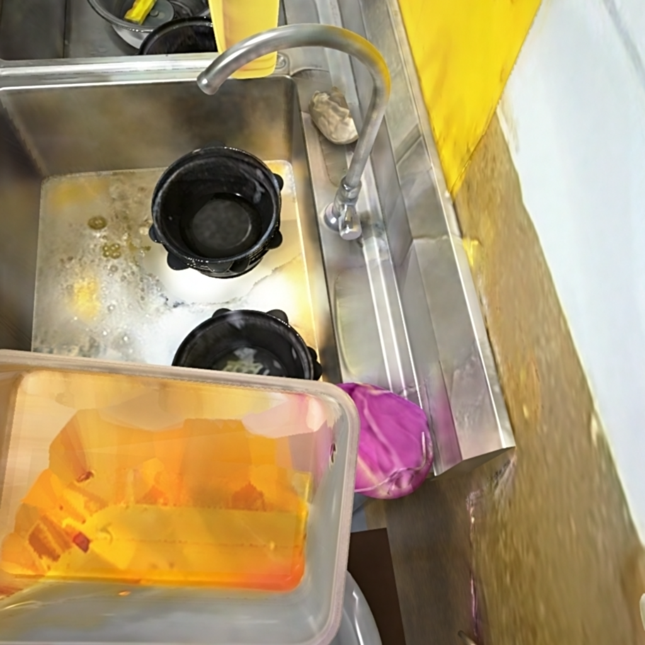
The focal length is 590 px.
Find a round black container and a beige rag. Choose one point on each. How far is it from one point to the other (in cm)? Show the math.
Round black container: pixel (257, 210), depth ≈ 95.8 cm
Beige rag: pixel (337, 113), depth ≈ 76.3 cm
Offset in the image plane ≈ 15.5 cm
Depth offset = 95.8 - 76.3 = 19.5 cm
Straight-line distance = sqrt(offset in the image plane^2 + depth offset^2) = sqrt(15.5^2 + 19.5^2) = 24.9 cm
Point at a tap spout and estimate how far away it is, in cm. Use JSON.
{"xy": [334, 37], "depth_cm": 46.0}
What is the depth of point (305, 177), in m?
0.808
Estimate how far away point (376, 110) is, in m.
0.553
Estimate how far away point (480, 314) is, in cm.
55.2
